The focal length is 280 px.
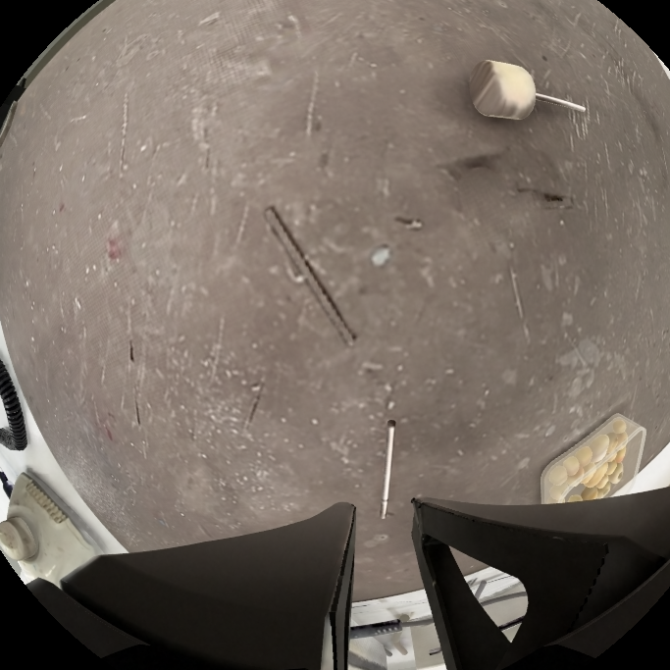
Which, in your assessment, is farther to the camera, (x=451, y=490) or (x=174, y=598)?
(x=451, y=490)

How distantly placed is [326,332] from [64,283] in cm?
12.0

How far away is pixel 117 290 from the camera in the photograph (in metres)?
0.084

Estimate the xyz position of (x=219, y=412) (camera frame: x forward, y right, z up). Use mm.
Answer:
(91, -41, -27)

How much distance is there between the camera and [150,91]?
6.5 centimetres

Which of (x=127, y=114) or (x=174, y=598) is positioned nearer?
(x=174, y=598)

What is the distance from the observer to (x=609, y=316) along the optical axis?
7.7 centimetres

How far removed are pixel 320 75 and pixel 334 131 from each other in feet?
0.080

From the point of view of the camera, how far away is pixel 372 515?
0.327 feet

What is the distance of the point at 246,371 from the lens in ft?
0.287

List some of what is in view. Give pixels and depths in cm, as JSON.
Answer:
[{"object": "felt polishing wheel", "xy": [493, 93], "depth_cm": 5.0}, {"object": "steel mandrel", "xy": [389, 444], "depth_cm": 8.7}]

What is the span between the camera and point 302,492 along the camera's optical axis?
9.8 cm

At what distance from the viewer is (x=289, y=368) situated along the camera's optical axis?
3.40 inches

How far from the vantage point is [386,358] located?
0.084 m

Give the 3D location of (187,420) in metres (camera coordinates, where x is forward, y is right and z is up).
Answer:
(0.093, -0.055, -0.032)

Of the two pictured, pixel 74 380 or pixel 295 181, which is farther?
pixel 74 380

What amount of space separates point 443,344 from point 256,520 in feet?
0.348
